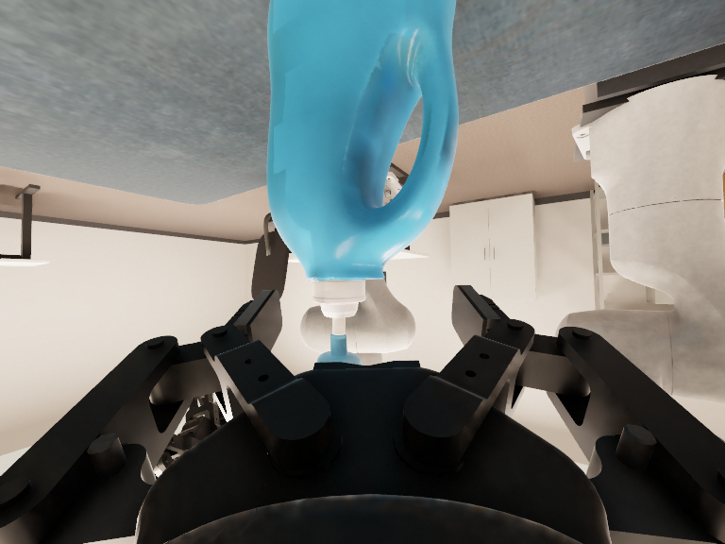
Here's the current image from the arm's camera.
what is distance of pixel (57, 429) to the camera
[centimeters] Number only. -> 6.5
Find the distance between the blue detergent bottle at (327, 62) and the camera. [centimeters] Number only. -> 18.1
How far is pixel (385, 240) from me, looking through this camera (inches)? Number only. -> 7.0
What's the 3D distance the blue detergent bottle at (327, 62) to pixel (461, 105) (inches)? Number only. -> 11.2
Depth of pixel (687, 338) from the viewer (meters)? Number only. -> 0.355
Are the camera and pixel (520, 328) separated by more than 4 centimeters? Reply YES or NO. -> YES
